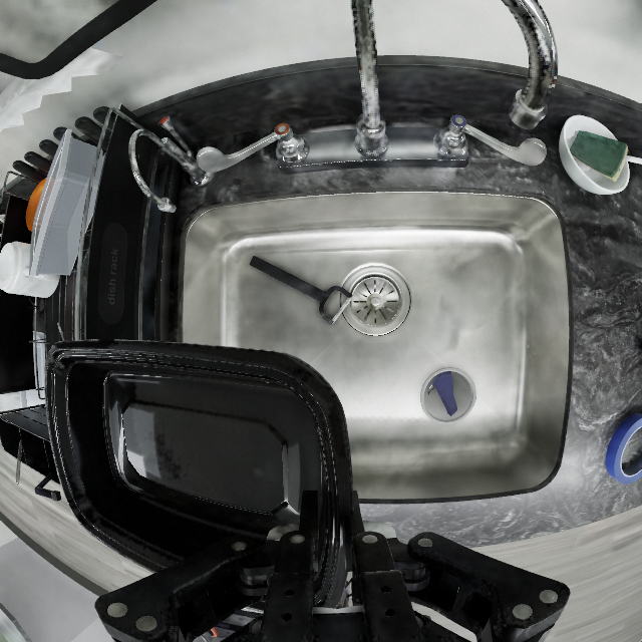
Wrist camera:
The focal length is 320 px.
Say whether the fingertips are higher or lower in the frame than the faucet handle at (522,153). lower
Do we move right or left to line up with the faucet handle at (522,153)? right
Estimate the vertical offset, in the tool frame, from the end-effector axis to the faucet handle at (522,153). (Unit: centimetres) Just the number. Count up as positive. 27.0
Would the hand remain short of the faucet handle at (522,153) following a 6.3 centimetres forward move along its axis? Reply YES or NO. YES
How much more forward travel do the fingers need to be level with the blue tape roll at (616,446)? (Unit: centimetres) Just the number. 14.8
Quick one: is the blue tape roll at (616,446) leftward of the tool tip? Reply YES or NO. NO
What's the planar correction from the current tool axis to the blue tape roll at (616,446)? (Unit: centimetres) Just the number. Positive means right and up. [40.5, -8.1]
